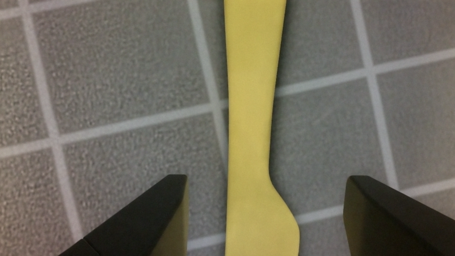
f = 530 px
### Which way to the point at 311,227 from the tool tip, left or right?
Hmm, right.

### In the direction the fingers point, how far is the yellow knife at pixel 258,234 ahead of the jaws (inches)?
Estimated 1.4in.

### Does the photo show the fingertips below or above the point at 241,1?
In the photo, the fingertips are below the point at 241,1.

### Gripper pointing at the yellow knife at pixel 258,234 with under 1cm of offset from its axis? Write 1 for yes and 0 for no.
0

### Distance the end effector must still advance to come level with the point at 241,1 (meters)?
0.055m ahead.

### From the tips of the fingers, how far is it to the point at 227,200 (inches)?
Looks like 1.8in.

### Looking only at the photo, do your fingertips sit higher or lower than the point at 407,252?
The fingertips are higher in the photo.

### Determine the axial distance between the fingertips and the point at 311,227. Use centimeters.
Around 4.0cm forward.

